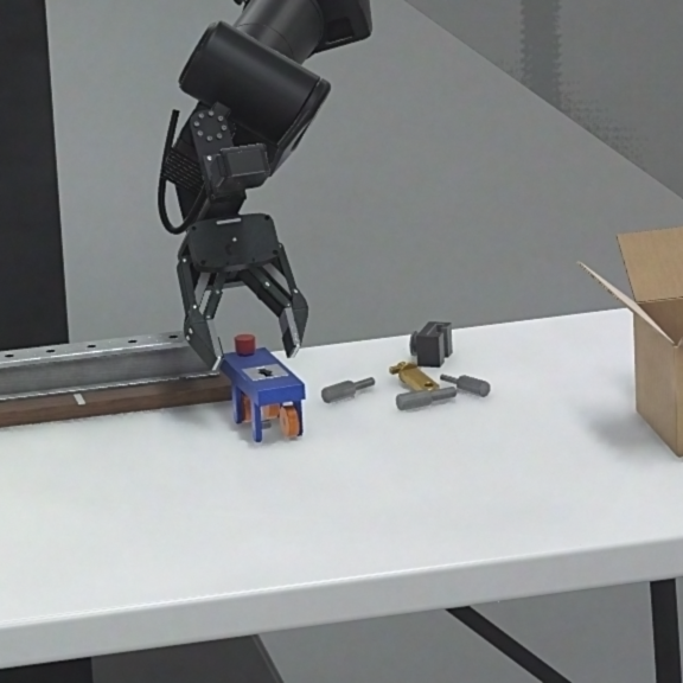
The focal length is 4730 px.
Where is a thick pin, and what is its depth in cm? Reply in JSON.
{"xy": [433, 395], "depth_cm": 425.1}
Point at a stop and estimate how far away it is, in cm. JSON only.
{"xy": [436, 351], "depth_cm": 434.7}
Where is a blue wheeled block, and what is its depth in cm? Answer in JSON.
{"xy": [256, 382], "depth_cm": 417.8}
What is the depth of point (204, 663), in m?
5.145
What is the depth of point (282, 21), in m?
4.396
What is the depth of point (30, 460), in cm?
418.2
